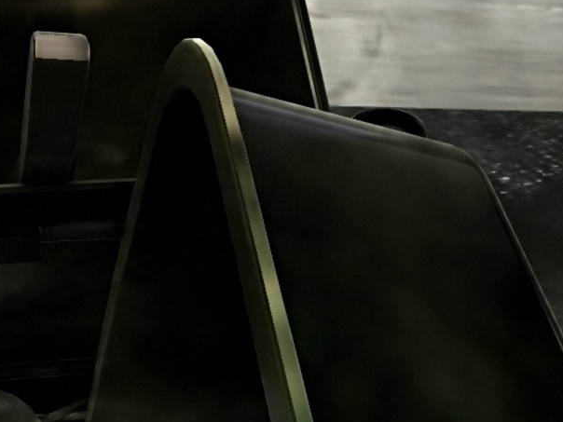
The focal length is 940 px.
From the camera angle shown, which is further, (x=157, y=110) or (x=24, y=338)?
(x=24, y=338)

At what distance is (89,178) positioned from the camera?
0.29 metres

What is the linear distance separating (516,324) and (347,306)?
26mm

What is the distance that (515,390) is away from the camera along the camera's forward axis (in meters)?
0.11

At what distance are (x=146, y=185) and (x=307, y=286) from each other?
0.07m

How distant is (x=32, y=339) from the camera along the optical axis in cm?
26.0

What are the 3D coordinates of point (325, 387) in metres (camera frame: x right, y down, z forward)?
(0.005, 0.019, 0.100)

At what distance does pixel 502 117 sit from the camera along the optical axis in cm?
41.9

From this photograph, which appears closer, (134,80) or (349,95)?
(134,80)

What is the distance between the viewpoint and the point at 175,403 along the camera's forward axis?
226 mm

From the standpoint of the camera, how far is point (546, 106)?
157.3 cm

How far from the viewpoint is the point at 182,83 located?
140 mm

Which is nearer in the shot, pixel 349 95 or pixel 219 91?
pixel 219 91

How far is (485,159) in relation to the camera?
0.41 metres

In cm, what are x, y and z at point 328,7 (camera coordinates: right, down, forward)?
(7.8, -33.8, 156.8)

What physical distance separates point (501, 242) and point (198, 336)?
3.52 inches

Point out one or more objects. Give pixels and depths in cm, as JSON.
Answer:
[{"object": "dark upright bar", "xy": [55, 141], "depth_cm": 15.9}]

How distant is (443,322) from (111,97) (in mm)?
156
